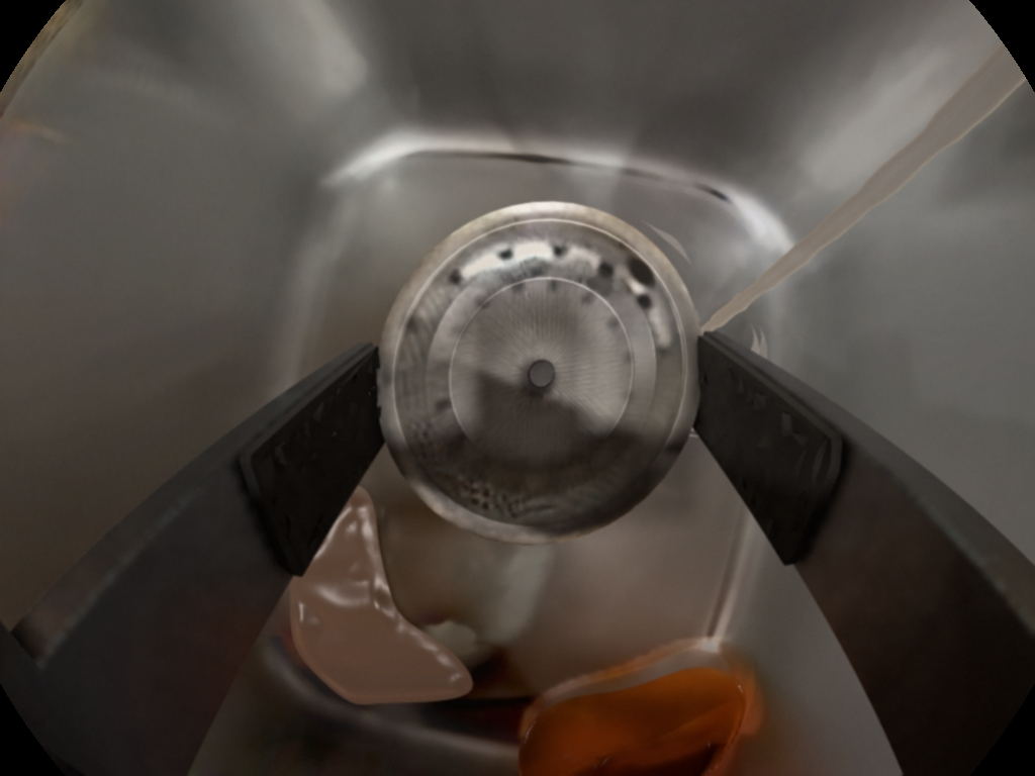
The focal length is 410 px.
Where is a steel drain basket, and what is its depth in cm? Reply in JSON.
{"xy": [501, 418], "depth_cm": 9.8}
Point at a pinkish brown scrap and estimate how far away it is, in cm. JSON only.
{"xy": [334, 642], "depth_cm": 21.5}
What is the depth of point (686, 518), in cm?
22.1
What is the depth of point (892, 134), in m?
0.110
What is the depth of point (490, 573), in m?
0.225
